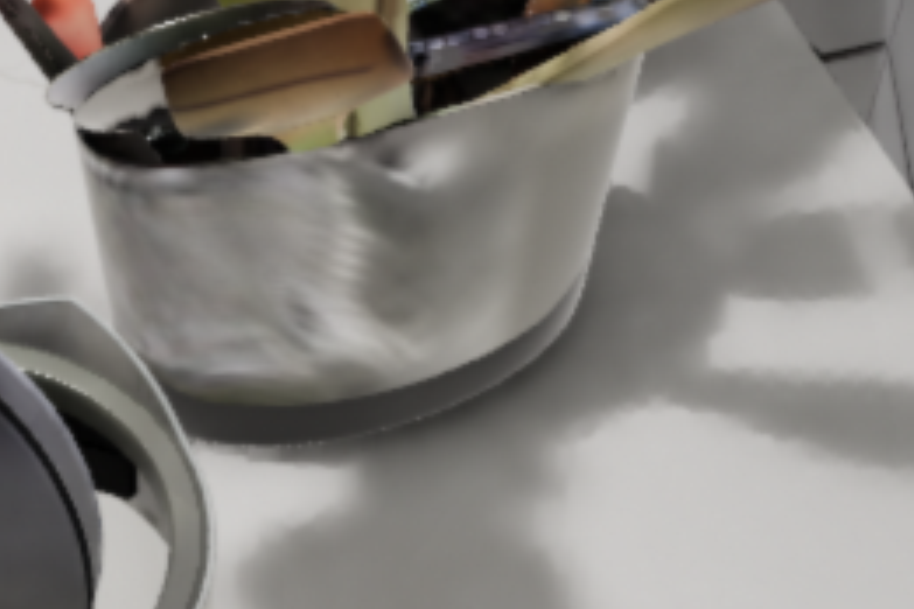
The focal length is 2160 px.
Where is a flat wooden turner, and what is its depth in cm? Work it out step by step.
Pixel: (306, 110)
Endpoints: (175, 123), (409, 58)
Apparent size = √((409 − 175)² + (123 − 58)²) = 243 px
Real size ≈ 6.5 cm
Depth = focal length × real size ÷ apparent size = 2160 × 6.5 ÷ 243 = 57.8 cm
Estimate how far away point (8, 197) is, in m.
0.883
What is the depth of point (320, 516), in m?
0.773
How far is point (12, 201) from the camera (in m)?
0.882
